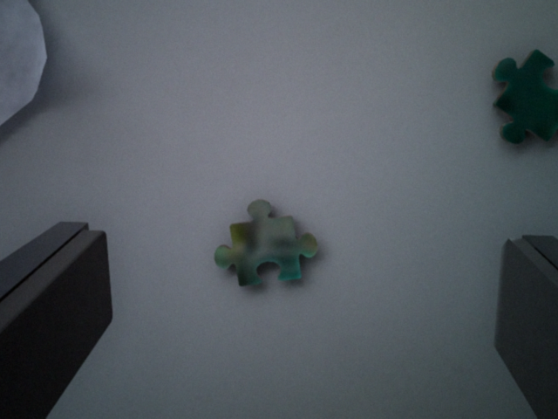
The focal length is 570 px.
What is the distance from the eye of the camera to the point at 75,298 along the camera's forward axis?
69 millimetres

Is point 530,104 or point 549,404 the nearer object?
point 549,404

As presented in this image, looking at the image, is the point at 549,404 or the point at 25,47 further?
the point at 25,47

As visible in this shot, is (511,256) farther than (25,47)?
No

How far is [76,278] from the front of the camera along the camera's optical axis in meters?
0.07

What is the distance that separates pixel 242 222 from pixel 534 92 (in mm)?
64

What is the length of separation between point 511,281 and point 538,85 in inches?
2.20

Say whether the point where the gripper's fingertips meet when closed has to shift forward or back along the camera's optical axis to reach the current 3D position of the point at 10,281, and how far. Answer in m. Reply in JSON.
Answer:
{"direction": "back", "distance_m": 0.019}

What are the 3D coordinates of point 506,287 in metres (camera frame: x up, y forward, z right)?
(-0.010, 0.076, 0.030)

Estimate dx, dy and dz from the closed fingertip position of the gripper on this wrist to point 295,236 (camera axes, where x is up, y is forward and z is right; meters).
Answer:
(0.005, 0.037, 0.000)

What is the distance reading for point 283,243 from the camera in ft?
0.39

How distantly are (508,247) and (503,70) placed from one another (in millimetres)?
52

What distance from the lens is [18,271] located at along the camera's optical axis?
64mm

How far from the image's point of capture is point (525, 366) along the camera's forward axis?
0.227 ft

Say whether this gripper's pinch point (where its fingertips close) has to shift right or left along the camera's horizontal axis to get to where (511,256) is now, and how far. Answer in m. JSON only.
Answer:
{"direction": "right", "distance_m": 0.027}

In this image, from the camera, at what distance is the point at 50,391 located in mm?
63

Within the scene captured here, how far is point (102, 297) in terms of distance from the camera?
7.9cm

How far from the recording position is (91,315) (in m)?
0.07

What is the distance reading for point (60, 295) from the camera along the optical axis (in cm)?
6.5

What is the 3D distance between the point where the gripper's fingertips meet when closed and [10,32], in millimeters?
80

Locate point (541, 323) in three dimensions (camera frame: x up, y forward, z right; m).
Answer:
(-0.013, 0.065, 0.030)

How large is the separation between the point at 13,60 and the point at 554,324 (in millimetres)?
107

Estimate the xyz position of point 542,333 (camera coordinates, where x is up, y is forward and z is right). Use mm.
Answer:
(-14, 64, 30)
